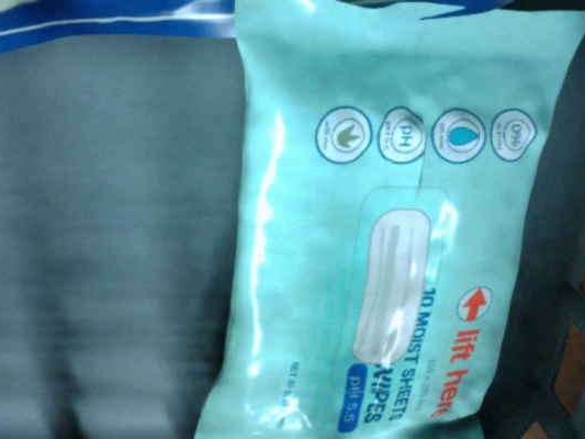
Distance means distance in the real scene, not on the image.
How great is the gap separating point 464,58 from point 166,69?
0.07 meters

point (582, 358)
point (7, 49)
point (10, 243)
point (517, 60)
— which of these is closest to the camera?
point (7, 49)

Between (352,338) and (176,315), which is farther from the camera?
(176,315)

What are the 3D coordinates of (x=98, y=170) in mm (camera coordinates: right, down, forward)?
(-49, -12, 191)

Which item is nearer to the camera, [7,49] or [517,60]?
[7,49]

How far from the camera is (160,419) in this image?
22.1 centimetres

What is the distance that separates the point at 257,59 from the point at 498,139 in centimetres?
5.9

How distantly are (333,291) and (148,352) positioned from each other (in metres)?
0.07

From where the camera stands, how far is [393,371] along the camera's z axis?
7.26 inches

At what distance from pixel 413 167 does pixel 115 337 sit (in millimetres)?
98

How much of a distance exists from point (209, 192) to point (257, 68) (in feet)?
0.17

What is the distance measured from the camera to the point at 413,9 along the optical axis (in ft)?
0.52

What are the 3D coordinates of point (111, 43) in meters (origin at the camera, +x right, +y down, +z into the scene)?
(-0.043, -0.042, 0.180)

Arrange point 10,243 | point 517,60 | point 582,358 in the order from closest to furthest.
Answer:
point 517,60 → point 10,243 → point 582,358

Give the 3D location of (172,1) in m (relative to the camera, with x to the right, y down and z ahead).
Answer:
(-0.024, -0.043, 0.149)

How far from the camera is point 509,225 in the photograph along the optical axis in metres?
0.18

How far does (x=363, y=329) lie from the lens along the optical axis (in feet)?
0.59

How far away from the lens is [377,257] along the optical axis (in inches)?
6.82

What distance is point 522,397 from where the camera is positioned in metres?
0.21

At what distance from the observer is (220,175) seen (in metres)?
0.19

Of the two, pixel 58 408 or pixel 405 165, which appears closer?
pixel 405 165

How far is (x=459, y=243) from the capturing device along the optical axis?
0.17 metres

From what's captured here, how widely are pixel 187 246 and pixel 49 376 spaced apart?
56mm
